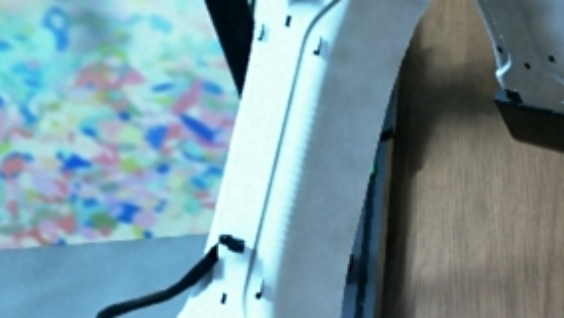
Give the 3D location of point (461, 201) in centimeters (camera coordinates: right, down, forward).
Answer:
(14.3, 3.4, 73.9)

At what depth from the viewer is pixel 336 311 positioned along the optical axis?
1.331 ft

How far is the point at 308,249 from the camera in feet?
1.263

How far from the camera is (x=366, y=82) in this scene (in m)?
0.384

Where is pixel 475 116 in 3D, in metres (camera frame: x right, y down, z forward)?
(0.172, -0.038, 0.827)

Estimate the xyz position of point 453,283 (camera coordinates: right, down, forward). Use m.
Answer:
(0.124, 0.089, 0.669)

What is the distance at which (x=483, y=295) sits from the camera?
65.2 centimetres

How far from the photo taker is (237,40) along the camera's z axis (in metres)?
0.552

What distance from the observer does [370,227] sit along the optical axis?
0.701 m

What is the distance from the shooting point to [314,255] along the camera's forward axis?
388 mm

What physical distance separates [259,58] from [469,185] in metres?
0.401

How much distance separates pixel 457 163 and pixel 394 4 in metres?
0.421

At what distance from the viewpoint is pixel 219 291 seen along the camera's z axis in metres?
0.393

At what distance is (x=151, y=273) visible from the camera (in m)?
1.959
